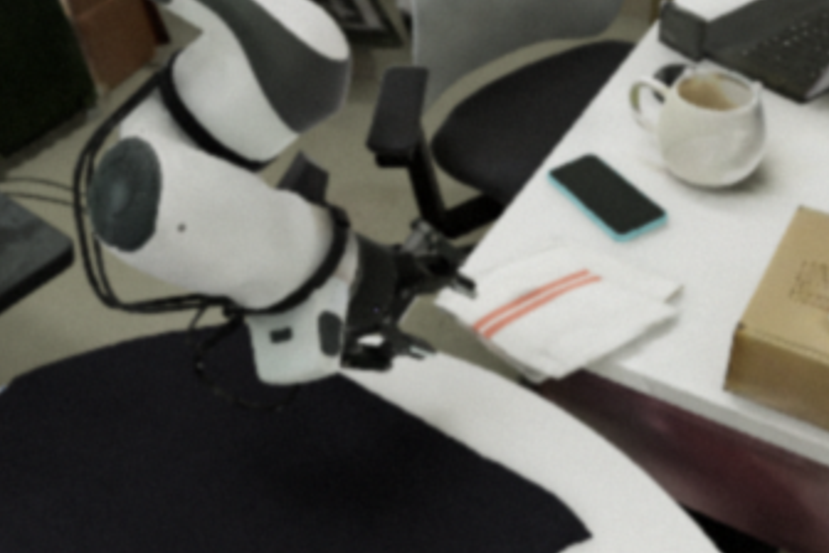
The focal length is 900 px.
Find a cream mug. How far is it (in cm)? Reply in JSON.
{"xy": [706, 129], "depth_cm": 95.0}
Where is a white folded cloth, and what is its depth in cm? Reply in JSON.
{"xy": [534, 319], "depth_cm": 84.7}
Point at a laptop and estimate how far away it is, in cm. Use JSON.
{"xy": [812, 43], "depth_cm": 118.3}
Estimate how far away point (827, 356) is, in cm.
71.2
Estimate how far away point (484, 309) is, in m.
0.862
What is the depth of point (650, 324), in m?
0.845
